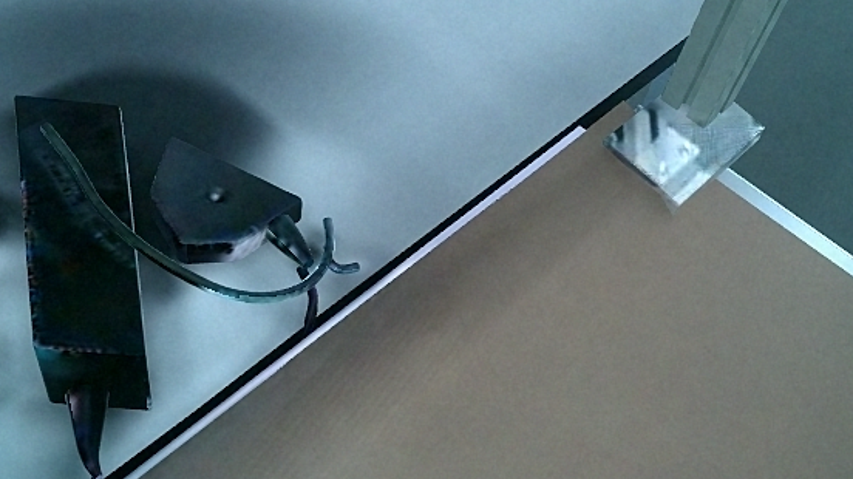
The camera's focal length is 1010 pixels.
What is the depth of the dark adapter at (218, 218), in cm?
61.9
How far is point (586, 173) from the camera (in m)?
0.703
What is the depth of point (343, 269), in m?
0.617
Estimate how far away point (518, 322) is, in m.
0.624
